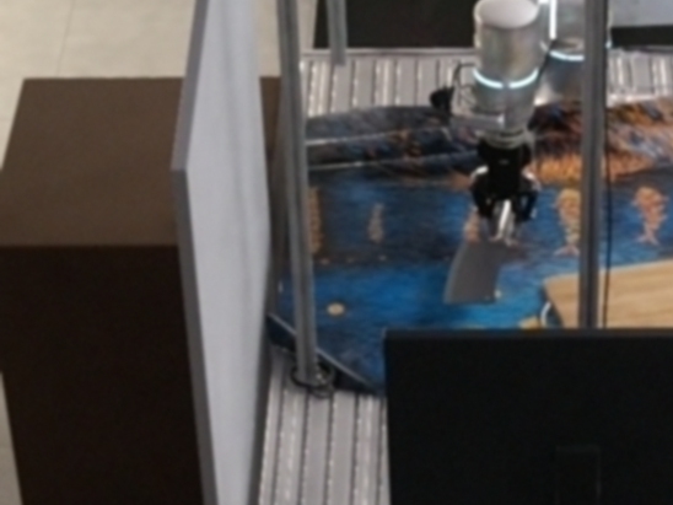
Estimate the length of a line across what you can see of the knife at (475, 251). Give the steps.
Physical span ≈ 7.9 cm
Endpoints: (459, 247), (503, 259)
Span in the image = √((503 − 459)² + (259 − 247)²) = 46 px
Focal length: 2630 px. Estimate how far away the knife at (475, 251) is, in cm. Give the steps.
Distance = focal length × physical span / span in the image = 2630 × 7.9 / 46 = 451.7 cm
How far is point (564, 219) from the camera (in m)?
4.57
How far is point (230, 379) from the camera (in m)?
3.78
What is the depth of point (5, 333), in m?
4.75
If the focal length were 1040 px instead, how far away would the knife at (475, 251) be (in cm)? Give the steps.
Distance = focal length × physical span / span in the image = 1040 × 7.9 / 46 = 178.6 cm
